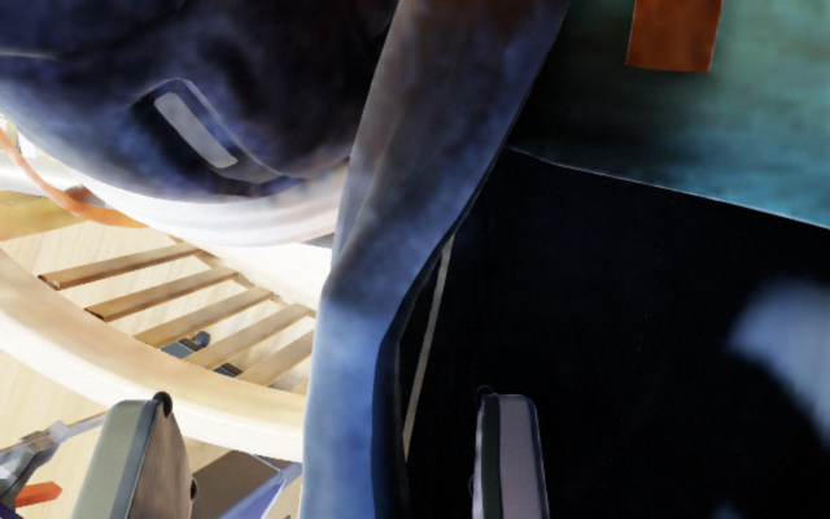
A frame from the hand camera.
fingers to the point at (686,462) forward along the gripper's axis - 25 mm
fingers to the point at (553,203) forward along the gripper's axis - 60 mm
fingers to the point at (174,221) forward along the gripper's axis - 56 mm
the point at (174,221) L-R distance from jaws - Left: 34 mm
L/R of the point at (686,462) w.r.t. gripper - Right
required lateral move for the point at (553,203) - Right
